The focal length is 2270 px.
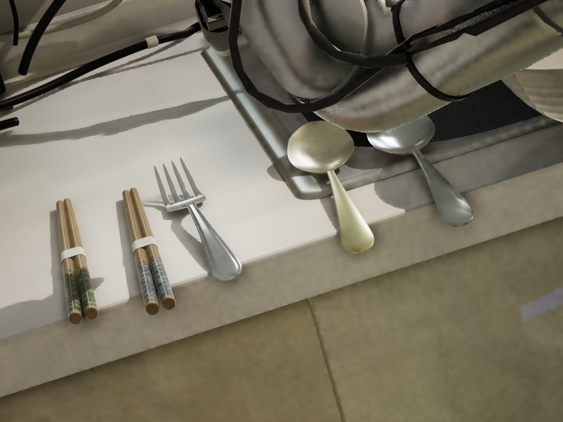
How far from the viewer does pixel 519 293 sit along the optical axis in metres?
1.413

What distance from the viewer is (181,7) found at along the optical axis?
74.92 inches

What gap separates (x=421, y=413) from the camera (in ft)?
4.673

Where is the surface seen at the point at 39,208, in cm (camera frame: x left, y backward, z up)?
(16.6, -155.3, 0.2)

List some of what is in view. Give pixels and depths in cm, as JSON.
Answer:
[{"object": "metal spoon", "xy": [319, 145], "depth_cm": 149.4}, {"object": "metal fork", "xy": [218, 264], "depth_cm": 134.9}, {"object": "chopsticks", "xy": [65, 211], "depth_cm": 151.5}, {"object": "silver spoon", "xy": [447, 200], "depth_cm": 134.4}]

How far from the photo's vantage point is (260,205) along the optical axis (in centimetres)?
143.8

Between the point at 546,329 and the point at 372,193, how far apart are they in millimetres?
141

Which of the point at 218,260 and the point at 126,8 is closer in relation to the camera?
the point at 218,260

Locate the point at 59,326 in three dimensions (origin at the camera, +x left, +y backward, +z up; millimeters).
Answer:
(131, -1340, -68)

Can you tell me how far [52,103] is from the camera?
5.906 ft

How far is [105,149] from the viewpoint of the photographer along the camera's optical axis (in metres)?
1.645

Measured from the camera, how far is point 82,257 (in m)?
1.412

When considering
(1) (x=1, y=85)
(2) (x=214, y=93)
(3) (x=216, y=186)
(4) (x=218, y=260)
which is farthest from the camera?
(1) (x=1, y=85)

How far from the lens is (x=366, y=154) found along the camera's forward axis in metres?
1.485

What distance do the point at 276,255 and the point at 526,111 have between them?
54.4cm

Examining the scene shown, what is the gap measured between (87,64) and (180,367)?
50.8 cm

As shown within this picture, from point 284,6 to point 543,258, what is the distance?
0.392 metres

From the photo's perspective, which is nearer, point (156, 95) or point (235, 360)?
point (235, 360)
